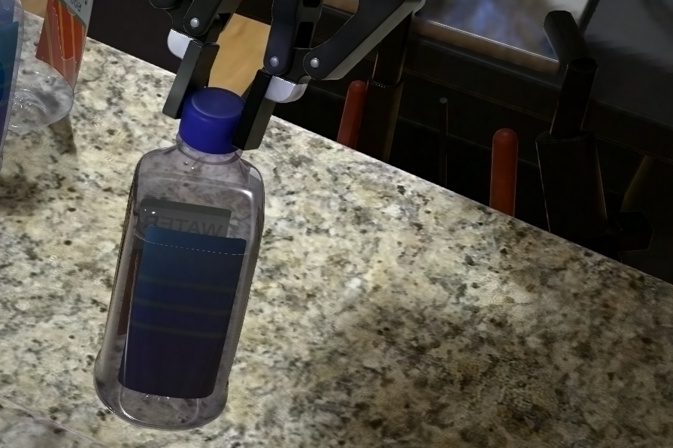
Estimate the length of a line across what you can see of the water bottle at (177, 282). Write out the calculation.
Real span ≈ 6.4 cm
Edge pixels: (115, 270), (248, 297)
Apparent span = √((248 − 115)² + (297 − 270)²) = 136 px
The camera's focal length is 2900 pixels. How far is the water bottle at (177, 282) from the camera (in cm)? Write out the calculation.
Depth = focal length × real span ÷ apparent span = 2900 × 6.4 ÷ 136 = 136.5 cm
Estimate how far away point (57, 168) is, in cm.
179.9
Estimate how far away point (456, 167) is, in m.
2.79
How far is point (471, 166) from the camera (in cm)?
278.6
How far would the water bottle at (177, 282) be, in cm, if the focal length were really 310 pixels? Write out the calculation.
Depth = focal length × real span ÷ apparent span = 310 × 6.4 ÷ 136 = 14.6 cm
